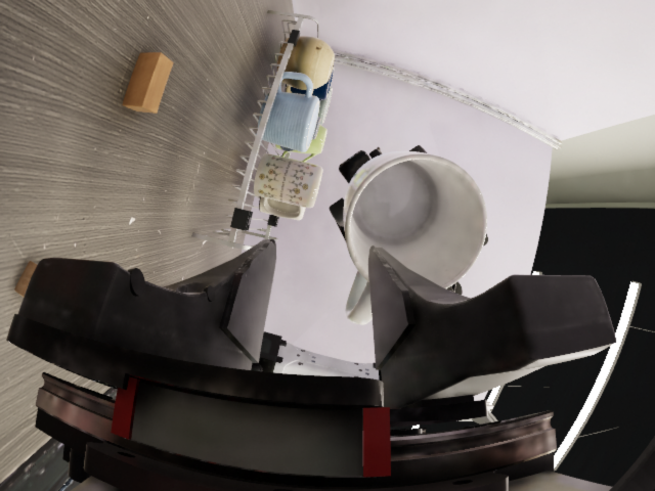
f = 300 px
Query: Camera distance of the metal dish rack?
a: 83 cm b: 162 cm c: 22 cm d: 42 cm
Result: d: 42 cm
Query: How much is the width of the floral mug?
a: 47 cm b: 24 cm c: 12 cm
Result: c: 12 cm
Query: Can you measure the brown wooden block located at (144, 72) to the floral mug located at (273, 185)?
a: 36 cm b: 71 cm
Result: a: 36 cm
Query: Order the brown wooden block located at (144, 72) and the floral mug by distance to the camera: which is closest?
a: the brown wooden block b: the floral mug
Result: a: the brown wooden block
